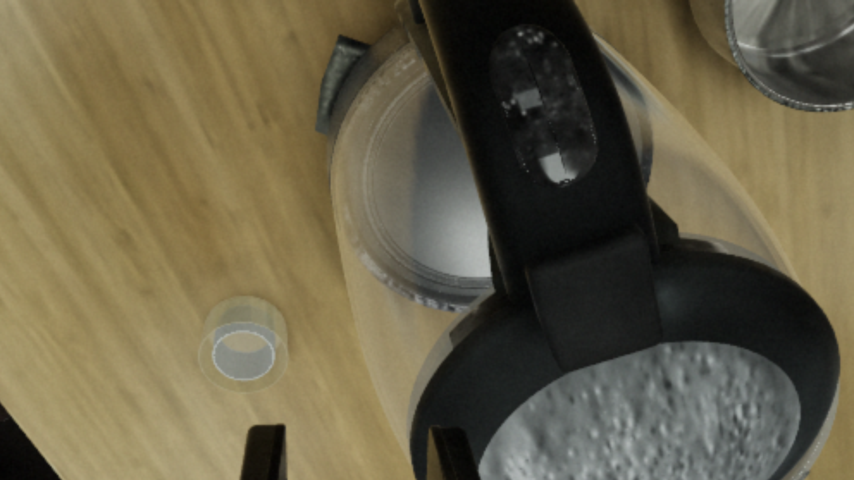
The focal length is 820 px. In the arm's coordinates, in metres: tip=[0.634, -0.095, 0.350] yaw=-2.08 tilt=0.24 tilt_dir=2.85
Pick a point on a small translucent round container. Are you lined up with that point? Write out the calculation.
Small translucent round container: pixel (259, 351)
Where the gripper would land: (315, 58)
Offset right in the image ≈ -0.037 m
Offset up in the image ≈ -0.172 m
Image right, in the arm's axes = (cos(yaw), sin(yaw)) = (cos(-2.08), sin(-2.08)) = (-0.487, -0.873)
Image up, in the arm's axes = (-sin(yaw), cos(yaw)) = (0.873, -0.487)
Move = offset right × image right + offset up × image up = -0.037 × (-0.487, -0.873) + (-0.172) × (0.873, -0.487) = (-0.132, 0.116) m
New position = tip + move = (0.634, -0.095) + (-0.132, 0.116) = (0.502, 0.021) m
Length of the move = √((-0.132)² + 0.116²) = 0.176 m
Lined up (within 0.02 m)? 0.176 ≥ 0.02, so no
